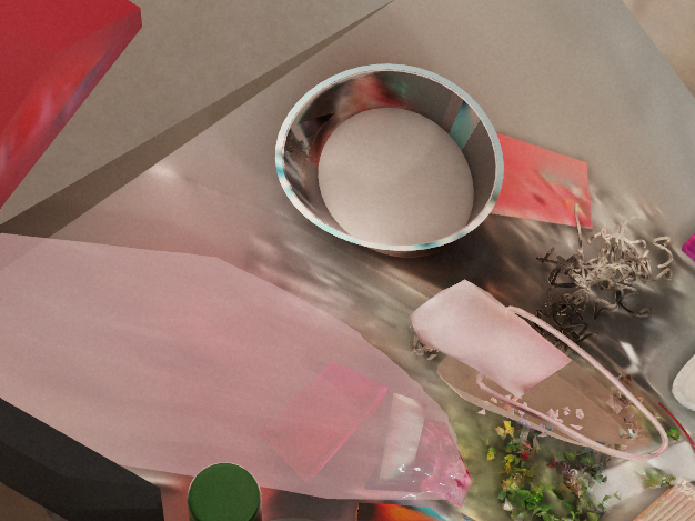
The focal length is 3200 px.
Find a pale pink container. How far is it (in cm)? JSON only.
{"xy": [519, 369], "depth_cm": 429.0}
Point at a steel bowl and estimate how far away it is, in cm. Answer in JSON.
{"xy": [422, 146], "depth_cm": 450.3}
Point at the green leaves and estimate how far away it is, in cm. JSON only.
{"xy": [576, 478], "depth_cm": 433.4}
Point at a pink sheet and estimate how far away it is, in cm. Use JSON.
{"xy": [542, 190], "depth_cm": 448.8}
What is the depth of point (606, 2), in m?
4.607
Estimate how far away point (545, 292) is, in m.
4.442
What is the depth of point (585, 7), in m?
4.603
